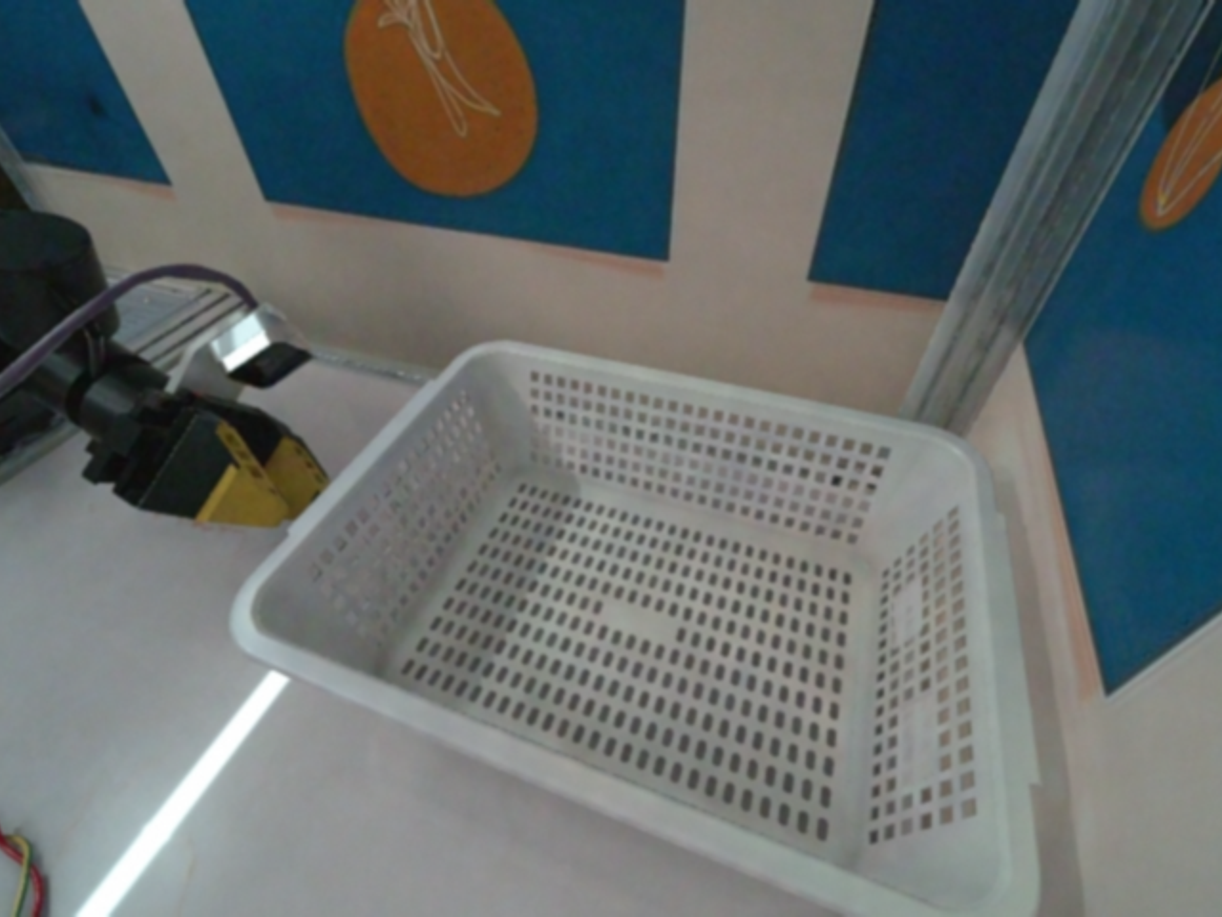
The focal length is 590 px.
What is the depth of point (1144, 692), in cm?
20.4
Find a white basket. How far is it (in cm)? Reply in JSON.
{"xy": [965, 864], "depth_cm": 21.9}
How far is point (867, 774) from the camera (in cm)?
30.7
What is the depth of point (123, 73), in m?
0.55
